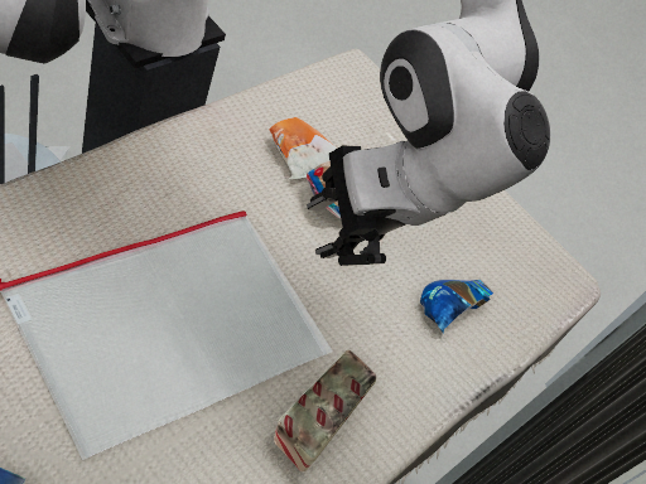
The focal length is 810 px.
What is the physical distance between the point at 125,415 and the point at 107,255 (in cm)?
21.2

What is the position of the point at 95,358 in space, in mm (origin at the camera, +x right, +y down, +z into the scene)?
(-259, 133, 925)

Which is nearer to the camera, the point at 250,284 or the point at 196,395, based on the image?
the point at 196,395

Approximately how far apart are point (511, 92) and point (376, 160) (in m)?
0.154

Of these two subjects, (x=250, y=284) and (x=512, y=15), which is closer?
(x=512, y=15)

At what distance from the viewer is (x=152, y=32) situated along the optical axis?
121.5 centimetres

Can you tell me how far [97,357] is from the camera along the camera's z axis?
36.48 inches

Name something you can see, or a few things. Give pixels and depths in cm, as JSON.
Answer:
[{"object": "translucent zip bag", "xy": [145, 363], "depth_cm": 94.0}, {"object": "small blue snack packet", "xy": [459, 298], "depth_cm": 110.0}, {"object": "rounded rectangular box", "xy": [333, 387], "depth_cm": 94.6}]

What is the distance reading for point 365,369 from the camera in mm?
974

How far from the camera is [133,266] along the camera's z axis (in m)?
1.010

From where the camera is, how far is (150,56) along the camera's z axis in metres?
1.228

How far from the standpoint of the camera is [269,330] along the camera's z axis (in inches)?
39.99

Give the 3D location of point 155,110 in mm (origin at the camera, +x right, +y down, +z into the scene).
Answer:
(-272, -215, 1322)

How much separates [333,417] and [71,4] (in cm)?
51.8

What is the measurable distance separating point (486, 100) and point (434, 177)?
0.093 meters

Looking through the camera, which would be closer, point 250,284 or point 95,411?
point 95,411

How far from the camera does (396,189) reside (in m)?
0.820

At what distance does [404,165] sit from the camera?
816mm
